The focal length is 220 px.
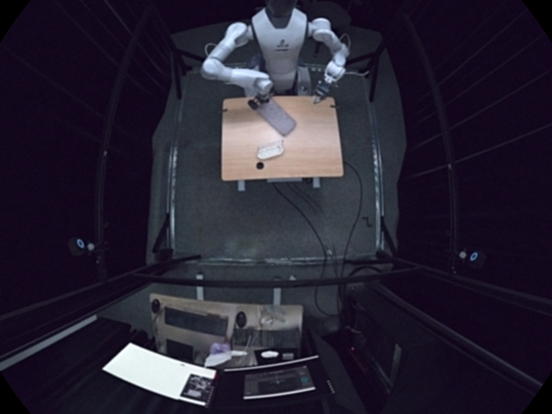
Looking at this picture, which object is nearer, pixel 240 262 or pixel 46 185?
pixel 46 185

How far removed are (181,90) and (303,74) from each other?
130.3 cm

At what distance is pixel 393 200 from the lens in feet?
6.714

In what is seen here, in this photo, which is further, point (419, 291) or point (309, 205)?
point (309, 205)

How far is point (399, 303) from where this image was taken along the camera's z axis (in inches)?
52.97

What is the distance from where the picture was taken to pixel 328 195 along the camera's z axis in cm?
203.5

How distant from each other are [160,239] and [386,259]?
1987mm

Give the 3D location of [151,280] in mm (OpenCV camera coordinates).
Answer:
(-812, 479, 1227)

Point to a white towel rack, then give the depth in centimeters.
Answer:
(276,149), 138.7 centimeters

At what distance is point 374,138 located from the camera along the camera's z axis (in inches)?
79.76

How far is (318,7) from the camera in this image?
65.64 inches

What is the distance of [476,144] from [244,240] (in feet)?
6.848

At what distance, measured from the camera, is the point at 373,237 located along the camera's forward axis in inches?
79.60

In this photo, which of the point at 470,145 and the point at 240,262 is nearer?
the point at 470,145

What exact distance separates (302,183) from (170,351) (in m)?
1.787

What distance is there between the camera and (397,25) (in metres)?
1.245

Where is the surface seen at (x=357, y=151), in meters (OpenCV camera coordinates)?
(0.818, -0.553, 2.066)

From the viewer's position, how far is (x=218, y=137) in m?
2.047
